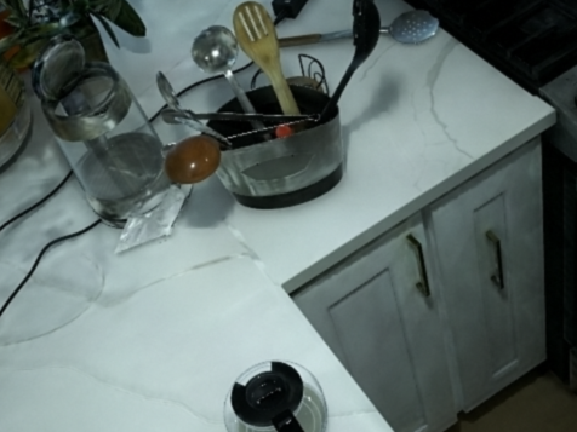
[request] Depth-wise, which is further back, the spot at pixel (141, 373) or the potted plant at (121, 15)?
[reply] The potted plant at (121, 15)
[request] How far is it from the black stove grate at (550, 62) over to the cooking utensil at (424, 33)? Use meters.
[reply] ~0.24 m
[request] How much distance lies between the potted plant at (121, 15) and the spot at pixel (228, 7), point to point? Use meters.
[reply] ~0.25 m
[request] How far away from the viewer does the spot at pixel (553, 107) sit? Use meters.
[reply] ~1.41 m
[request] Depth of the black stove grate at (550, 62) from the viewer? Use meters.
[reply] ~1.41 m
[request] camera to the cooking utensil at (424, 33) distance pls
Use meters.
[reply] ~1.57 m
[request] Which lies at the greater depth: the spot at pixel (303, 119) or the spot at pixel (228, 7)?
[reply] The spot at pixel (228, 7)
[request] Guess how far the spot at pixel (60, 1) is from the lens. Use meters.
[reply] ~1.62 m
